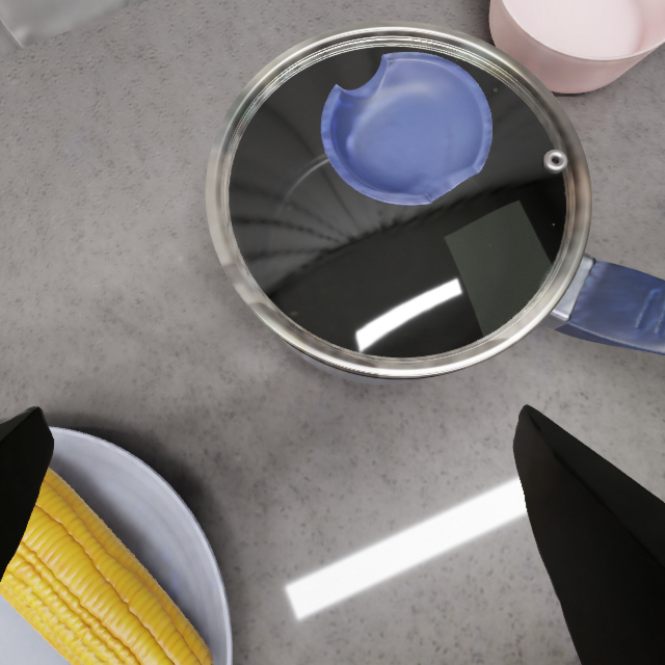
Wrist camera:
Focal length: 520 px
Taking depth into account, what's the distance between the point at (486, 113) and the glass pot lid at (411, 156)? -> 1.2 in
The point at (621, 24) or the point at (347, 96): which one is nearer the camera? -> the point at (347, 96)
How much more remote from the camera is the point at (230, 641) than the point at (486, 113)? -> 2.5 in
How far does the camera sit from the glass pot lid at (411, 156)? -> 7.7 in
What's the distance between the point at (621, 24) and the point at (641, 623)? -> 15.7 in
does the point at (641, 623) sit closer to the lens than the point at (90, 453) does
True or false? -> true
